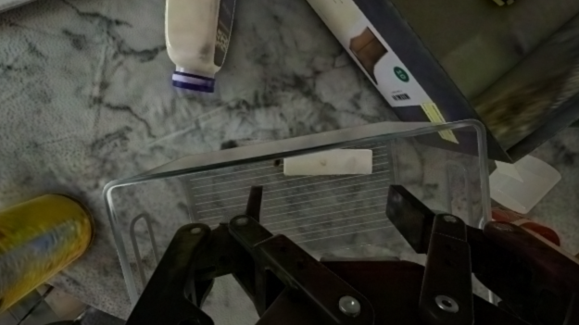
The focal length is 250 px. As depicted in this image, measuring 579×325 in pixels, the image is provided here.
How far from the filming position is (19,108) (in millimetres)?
260

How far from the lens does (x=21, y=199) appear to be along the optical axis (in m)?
0.279

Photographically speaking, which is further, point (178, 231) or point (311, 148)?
point (311, 148)

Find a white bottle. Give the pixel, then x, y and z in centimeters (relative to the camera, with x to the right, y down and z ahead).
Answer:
(202, 44), at (-7.4, -9.9, 20.3)

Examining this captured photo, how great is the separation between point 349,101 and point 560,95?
0.166 meters

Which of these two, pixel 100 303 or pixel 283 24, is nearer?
pixel 283 24

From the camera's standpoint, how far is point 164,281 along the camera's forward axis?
0.079 m

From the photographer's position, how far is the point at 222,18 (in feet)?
0.709

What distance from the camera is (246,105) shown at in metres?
0.277

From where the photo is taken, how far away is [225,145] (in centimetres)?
28.4

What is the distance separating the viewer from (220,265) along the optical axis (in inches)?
4.24

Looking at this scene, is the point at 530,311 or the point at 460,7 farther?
the point at 460,7

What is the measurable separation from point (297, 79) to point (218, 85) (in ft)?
0.289

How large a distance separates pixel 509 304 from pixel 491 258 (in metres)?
0.016

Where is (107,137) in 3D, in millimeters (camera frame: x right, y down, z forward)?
(-204, -29, 273)

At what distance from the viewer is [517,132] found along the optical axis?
20.6cm

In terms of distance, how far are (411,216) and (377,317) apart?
74 millimetres

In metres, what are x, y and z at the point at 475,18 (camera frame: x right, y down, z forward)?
(0.199, -0.157, 0.274)
